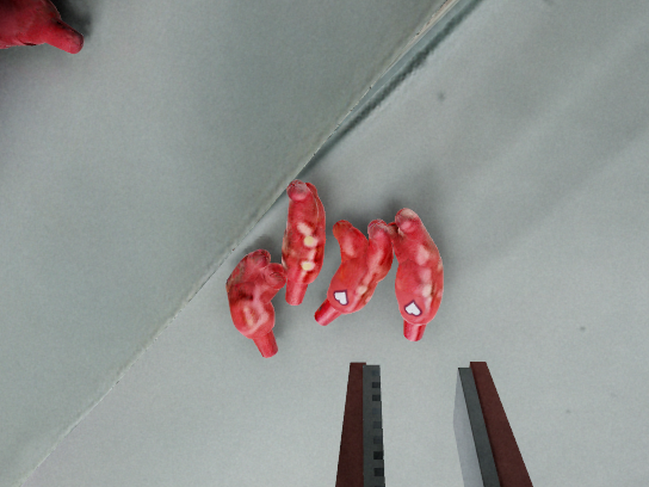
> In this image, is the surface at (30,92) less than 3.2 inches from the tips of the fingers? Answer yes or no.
no
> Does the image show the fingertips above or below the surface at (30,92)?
In the image, the fingertips are below the surface at (30,92).
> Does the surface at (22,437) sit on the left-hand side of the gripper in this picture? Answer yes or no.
yes
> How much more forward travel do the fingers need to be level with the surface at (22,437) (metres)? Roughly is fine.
It's 0.06 metres.
